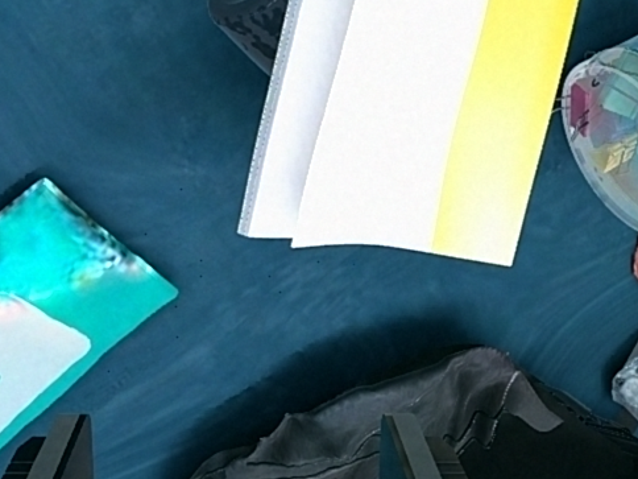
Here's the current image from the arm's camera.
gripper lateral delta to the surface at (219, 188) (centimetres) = 1.2 to the left
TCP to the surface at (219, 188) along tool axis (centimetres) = 24.4
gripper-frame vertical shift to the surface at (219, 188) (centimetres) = 0.8 up
